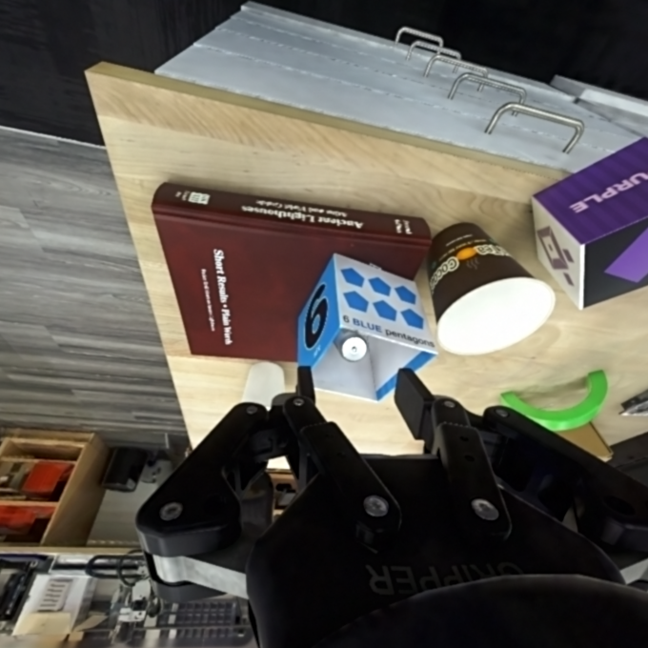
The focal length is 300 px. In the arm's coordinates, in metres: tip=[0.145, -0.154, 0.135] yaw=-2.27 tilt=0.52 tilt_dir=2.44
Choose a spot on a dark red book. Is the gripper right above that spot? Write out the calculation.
Dark red book: pixel (248, 256)
Going straight down, the gripper lands at: (335, 234)
Error right in the image ≈ -0.078 m
Error up in the image ≈ -0.027 m
Image right, in the arm's axes = (cos(yaw), sin(yaw)) = (cos(-2.27), sin(-2.27)) = (-0.644, -0.765)
Image up, in the arm's axes = (-sin(yaw), cos(yaw)) = (0.765, -0.644)
Move = error right × image right + error up × image up = -0.078 × (-0.644, -0.765) + (-0.027) × (0.765, -0.644) = (0.030, 0.077) m
Goal = tip + move = (0.145, -0.154) + (0.030, 0.077) = (0.175, -0.077) m
Length of the move = √(0.030² + 0.077²) = 0.083 m
Lined up (within 0.02 m)? 0.083 ≥ 0.02, so no
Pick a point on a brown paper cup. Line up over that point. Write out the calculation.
Brown paper cup: pixel (495, 297)
Going straight down, the gripper lands at: (335, 234)
Error right in the image ≈ 0.165 m
Error up in the image ≈ -0.053 m
Image right, in the arm's axes = (cos(yaw), sin(yaw)) = (cos(-2.27), sin(-2.27)) = (-0.644, -0.765)
Image up, in the arm's axes = (-sin(yaw), cos(yaw)) = (0.765, -0.644)
Move = error right × image right + error up × image up = 0.165 × (-0.644, -0.765) + (-0.053) × (0.765, -0.644) = (-0.147, -0.092) m
Goal = tip + move = (0.145, -0.154) + (-0.147, -0.092) = (-0.002, -0.246) m
Length of the move = √((-0.147)² + (-0.092)²) = 0.173 m
Lined up already (within 0.02 m)? 0.173 ≥ 0.02, so no
